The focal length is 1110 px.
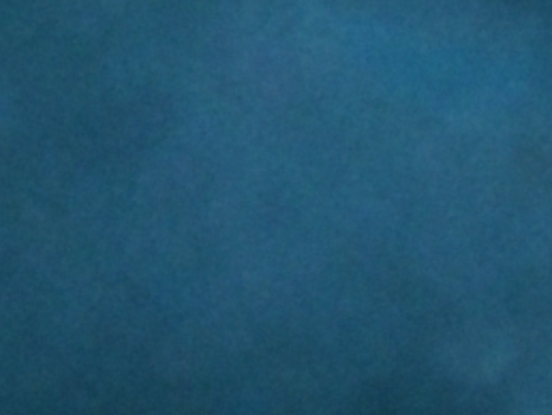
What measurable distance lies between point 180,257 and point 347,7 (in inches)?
1.98

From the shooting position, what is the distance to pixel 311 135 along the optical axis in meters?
0.19

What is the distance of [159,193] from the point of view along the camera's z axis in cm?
18.6

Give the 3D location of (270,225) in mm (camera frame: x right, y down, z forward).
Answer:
(-1, 3, 190)

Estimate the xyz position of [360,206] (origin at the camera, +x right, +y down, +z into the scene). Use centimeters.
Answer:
(1.4, 0.0, 19.1)

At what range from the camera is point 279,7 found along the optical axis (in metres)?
0.18

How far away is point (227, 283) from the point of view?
19.1 cm

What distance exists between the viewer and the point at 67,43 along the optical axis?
0.589 ft

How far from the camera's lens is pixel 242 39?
7.20 inches

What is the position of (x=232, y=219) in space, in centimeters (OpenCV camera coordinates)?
(-0.8, 0.2, 18.9)

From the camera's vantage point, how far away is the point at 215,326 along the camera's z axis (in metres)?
0.19

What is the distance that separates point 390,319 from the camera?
19.6 centimetres

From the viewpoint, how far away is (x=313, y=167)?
0.619ft
